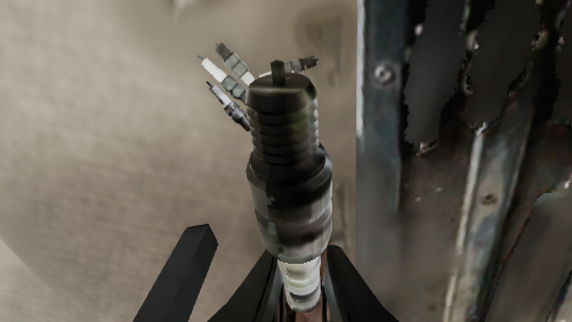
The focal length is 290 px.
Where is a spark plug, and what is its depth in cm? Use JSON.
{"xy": [291, 135], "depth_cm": 5.1}
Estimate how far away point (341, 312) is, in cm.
6.0
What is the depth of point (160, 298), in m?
0.36
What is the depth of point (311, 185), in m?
0.06
